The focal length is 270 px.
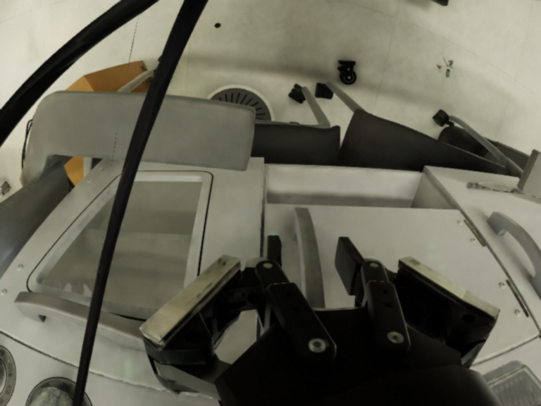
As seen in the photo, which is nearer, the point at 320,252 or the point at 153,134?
the point at 153,134

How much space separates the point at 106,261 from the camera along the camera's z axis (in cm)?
9.3

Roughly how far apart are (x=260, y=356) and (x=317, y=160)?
373mm

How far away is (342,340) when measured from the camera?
0.078 meters

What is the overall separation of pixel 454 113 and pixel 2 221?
3.866 ft

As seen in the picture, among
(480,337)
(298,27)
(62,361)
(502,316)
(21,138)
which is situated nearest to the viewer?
(480,337)

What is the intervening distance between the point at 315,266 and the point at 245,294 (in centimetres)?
6.2

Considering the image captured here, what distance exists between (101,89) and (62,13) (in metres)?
0.521

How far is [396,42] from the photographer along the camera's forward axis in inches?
25.85

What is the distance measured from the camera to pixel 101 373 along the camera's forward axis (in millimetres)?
117

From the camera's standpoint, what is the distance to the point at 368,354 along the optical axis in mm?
71

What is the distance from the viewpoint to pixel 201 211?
0.840ft

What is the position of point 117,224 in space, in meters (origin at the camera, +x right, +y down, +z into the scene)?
(-0.059, 0.008, 0.090)

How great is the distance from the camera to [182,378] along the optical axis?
7.0cm

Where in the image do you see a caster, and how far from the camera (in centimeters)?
(348,77), 71.0 centimeters

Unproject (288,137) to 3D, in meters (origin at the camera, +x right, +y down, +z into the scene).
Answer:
(0.027, -0.098, 0.386)

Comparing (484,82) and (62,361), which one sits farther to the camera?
(484,82)

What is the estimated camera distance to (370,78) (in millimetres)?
732
